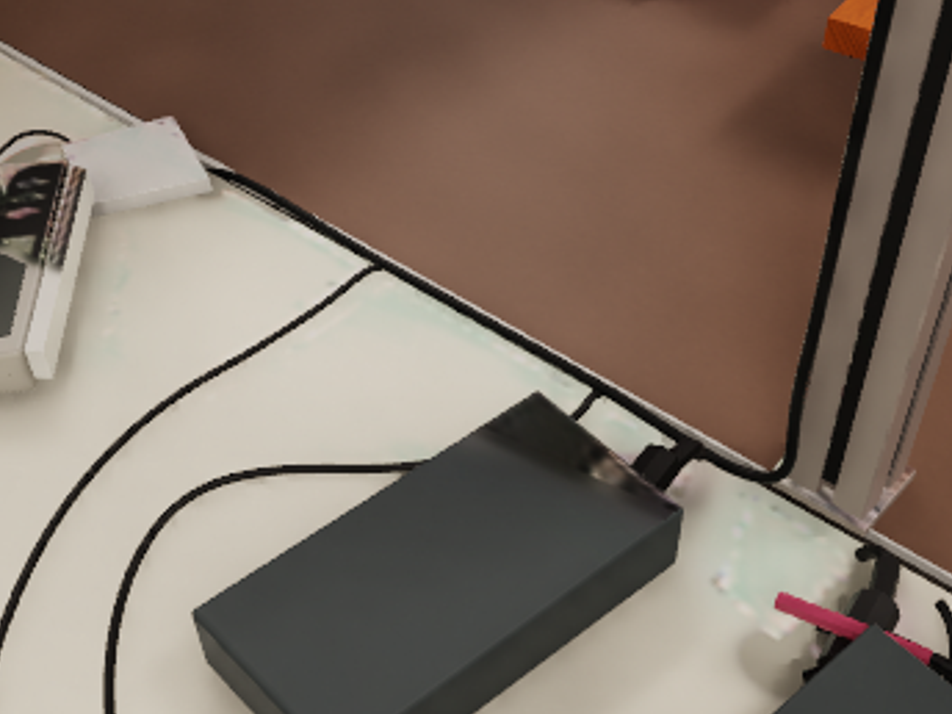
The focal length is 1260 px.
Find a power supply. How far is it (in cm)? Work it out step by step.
Location: (391, 574)
Opposite edges: (375, 492), (517, 681)
Size in the image = sqrt((517 - 375)^2 + (681 - 492)^2) = 236 px
Actual size: about 10.0 cm
Depth = focal length * actual size / size in the image = 1260 * 10.0 / 236 = 53.4 cm
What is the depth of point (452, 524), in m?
0.532
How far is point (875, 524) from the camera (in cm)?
57.6
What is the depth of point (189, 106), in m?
0.834
